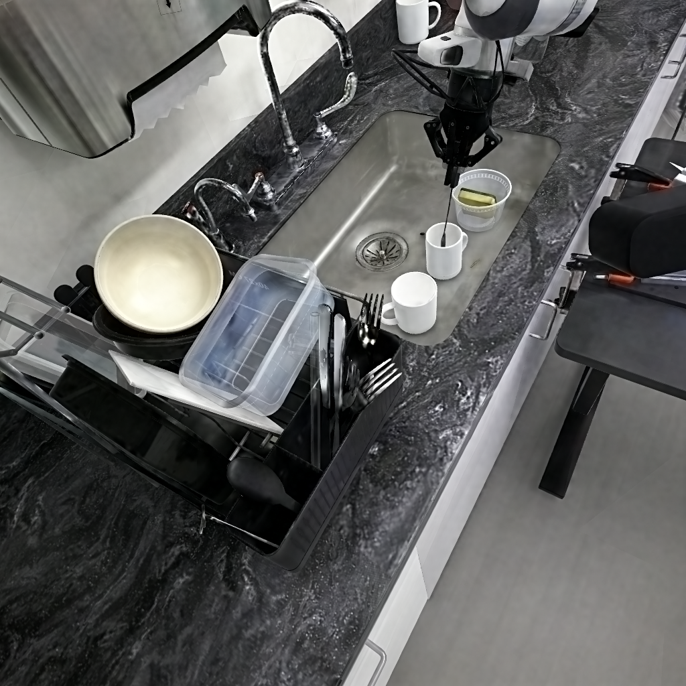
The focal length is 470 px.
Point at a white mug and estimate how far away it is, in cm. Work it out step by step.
Pixel: (445, 264)
Edge pixels: (426, 250), (462, 250)
Apparent span = 462 - 426 = 36 px
Real span ≈ 6.9 cm
Distance from the camera = focal length * real span / apparent span = 470 * 6.9 / 36 = 90.1 cm
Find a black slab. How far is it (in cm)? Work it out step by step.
Pixel: (132, 418)
Edge pixels: (129, 452), (157, 408)
Apparent span = sqrt((157 - 129)^2 + (452 - 408)^2) = 52 px
Real span ≈ 4.6 cm
Distance from the camera = focal length * real span / apparent span = 470 * 4.6 / 52 = 41.6 cm
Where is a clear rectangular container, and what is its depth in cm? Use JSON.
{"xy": [234, 364], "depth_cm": 59.5}
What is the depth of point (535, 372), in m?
1.45
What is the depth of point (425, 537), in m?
0.74
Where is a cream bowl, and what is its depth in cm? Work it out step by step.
Pixel: (168, 262)
Edge pixels: (158, 214), (158, 333)
Apparent span = 333 - 214 = 119 px
Real span ≈ 15.2 cm
Distance from the camera = focal length * real span / apparent span = 470 * 15.2 / 119 = 60.0 cm
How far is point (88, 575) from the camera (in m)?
0.59
